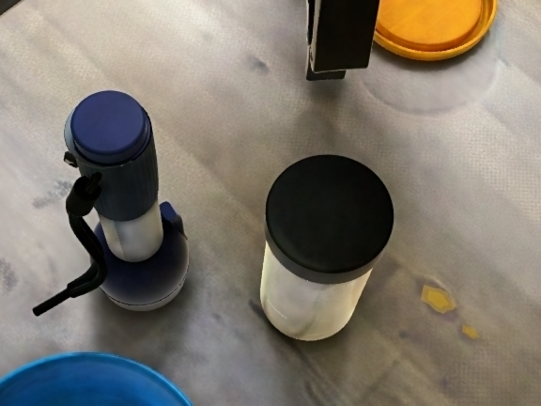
For the point at (x=65, y=74) and the point at (x=116, y=279), which is farther from the camera?
Answer:
The point at (x=65, y=74).
For the point at (x=69, y=23) and the point at (x=78, y=326), which is farther from the camera?
Answer:
The point at (x=69, y=23).
what depth is the point at (x=5, y=151) at
In centimeters, please.
Answer:
48 cm.
Checking: how far is the point at (x=228, y=248) from my camera right now (centimeters)?
Answer:
46 cm.
How far is the point at (x=226, y=238) from where the picture was taken (centimeters)?
Answer:
46 cm.
